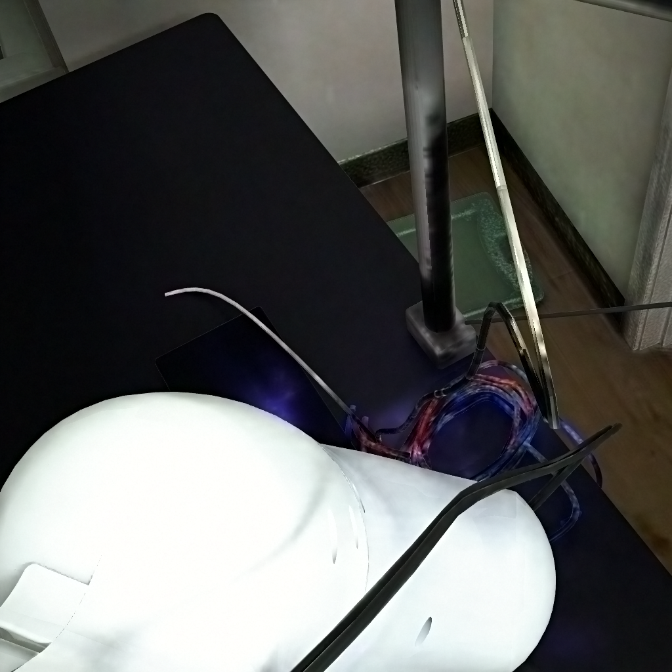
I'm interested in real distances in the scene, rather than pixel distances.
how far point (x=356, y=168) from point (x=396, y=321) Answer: approx 112.4 cm
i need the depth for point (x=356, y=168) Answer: It's about 220.2 cm away.
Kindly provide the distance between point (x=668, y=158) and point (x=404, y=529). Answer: Approximately 121.5 cm.
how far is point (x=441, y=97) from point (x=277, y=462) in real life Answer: Around 58.4 cm.
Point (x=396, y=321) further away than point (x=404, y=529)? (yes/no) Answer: Yes.
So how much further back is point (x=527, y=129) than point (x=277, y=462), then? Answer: Depth difference is 176.3 cm.
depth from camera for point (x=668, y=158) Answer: About 151.6 cm.
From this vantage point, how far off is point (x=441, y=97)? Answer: About 82.0 cm from the camera.
